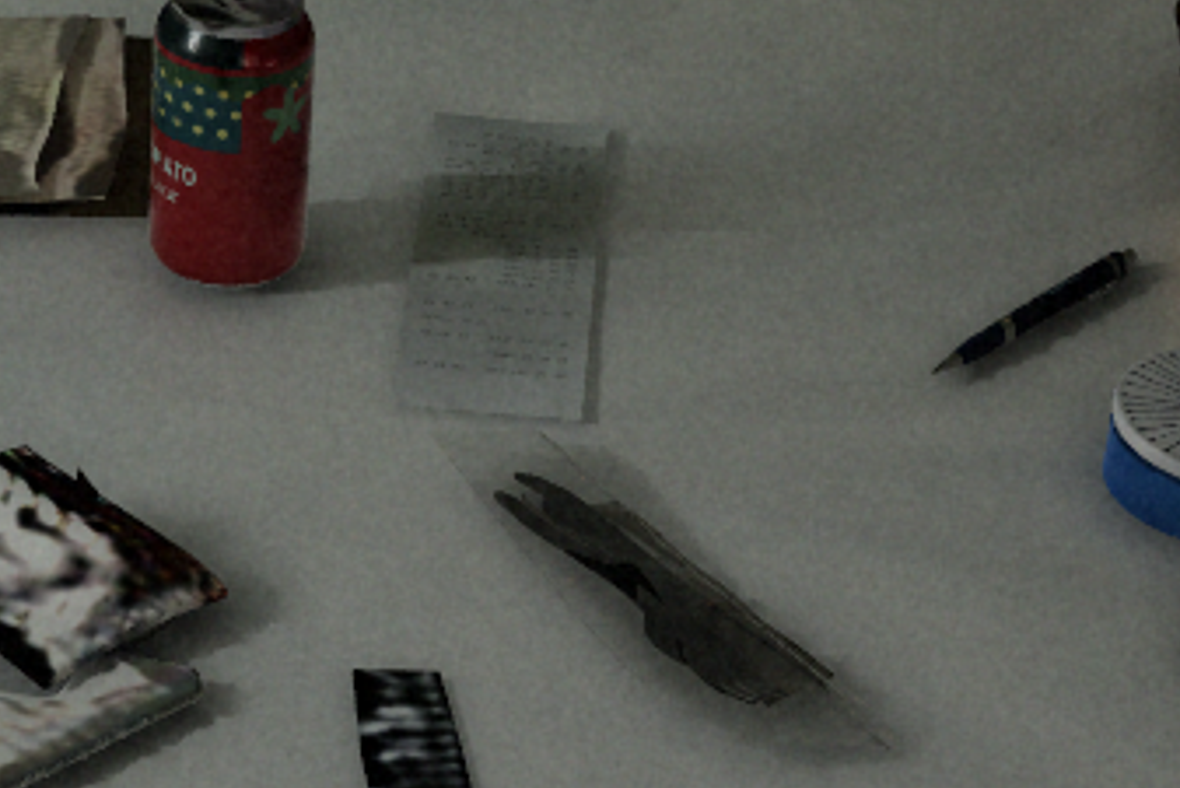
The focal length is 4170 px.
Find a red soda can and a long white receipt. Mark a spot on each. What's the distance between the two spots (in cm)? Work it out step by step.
Red soda can: at (229, 15), depth ~ 169.2 cm
Long white receipt: at (488, 341), depth ~ 173.0 cm
Difference across the image ~ 16.5 cm
Depth difference = 173.0 - 169.2 = 3.8 cm
Straight-line distance = sqrt(difference across the image**2 + depth difference**2) = sqrt(16.5**2 + 3.8**2) = 16.9 cm
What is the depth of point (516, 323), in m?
1.744
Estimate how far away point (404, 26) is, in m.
1.954
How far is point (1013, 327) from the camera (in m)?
1.767
